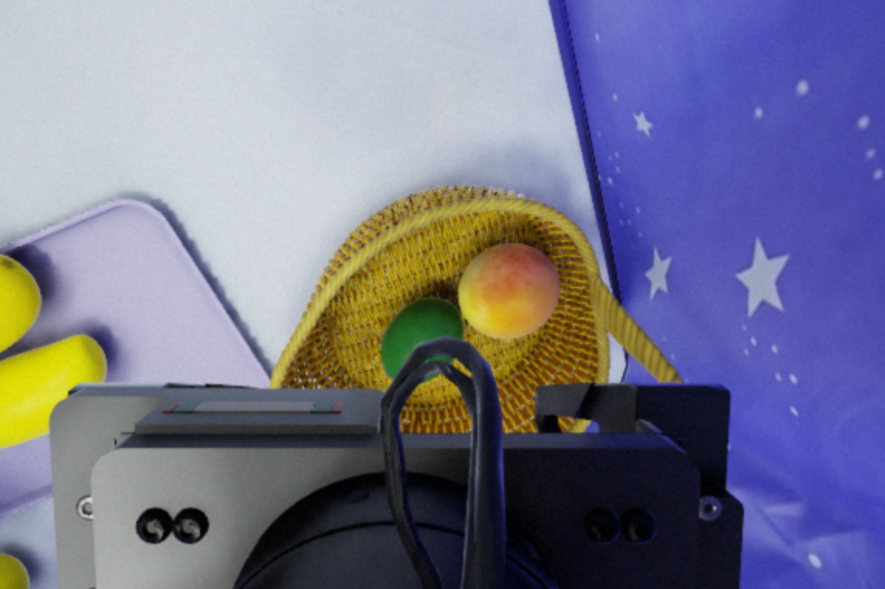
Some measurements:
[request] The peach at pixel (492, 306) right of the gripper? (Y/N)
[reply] Y
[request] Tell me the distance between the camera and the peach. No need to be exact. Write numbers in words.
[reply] thirty-seven centimetres
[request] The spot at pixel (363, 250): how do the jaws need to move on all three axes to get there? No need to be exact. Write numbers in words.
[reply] left by three centimetres, then up by five centimetres, then forward by fifteen centimetres
